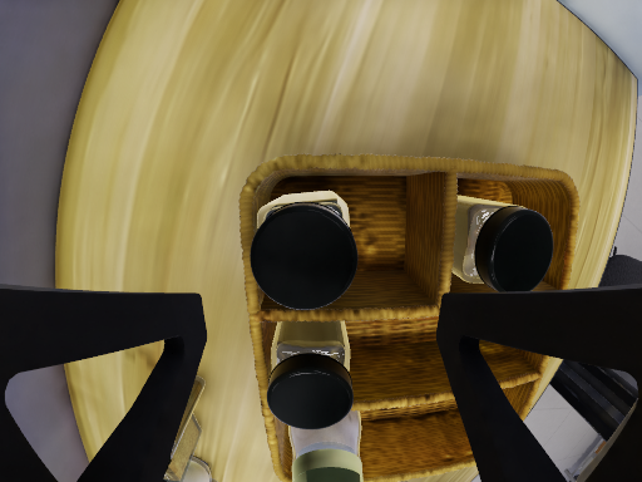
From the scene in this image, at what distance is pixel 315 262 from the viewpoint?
11.4 cm

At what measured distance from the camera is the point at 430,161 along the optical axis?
136mm

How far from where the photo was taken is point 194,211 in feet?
0.722

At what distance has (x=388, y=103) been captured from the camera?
0.676ft

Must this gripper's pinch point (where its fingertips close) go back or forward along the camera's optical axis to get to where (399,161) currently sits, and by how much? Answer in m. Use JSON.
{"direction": "forward", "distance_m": 0.058}

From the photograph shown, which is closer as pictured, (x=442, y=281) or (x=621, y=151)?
(x=442, y=281)

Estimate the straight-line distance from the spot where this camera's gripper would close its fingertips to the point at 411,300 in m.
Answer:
0.105

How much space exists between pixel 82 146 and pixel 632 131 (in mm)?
610

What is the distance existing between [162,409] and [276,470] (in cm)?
19.2

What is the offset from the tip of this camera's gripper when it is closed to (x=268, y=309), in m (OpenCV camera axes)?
(-0.029, 0.016, 0.080)

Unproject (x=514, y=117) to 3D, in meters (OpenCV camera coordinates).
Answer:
(0.169, -0.108, 0.208)

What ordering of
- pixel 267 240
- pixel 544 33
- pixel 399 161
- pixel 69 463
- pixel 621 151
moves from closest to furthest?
pixel 267 240 < pixel 399 161 < pixel 544 33 < pixel 621 151 < pixel 69 463

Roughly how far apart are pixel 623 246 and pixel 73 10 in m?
2.092

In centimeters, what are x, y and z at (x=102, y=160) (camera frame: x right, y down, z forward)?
(-19.3, -7.1, 20.7)

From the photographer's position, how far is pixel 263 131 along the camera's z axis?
0.209 metres

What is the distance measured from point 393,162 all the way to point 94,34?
0.286 m

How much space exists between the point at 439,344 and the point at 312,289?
0.183ft

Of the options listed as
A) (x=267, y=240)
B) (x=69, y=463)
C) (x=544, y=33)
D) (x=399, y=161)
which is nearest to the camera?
(x=267, y=240)

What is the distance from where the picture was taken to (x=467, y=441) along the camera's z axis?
21.7 cm

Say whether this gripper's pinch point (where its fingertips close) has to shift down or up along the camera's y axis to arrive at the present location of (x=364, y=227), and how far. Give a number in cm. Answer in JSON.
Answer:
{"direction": "up", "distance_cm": 3.1}

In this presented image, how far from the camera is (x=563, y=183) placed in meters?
0.143

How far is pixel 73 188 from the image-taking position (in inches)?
8.32

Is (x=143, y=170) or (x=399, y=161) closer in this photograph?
(x=399, y=161)

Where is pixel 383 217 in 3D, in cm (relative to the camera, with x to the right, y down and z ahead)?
(4.6, -1.7, 21.6)

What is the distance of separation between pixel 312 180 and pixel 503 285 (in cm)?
14.3

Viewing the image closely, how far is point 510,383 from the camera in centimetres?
16.9

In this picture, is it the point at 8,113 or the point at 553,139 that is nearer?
the point at 8,113
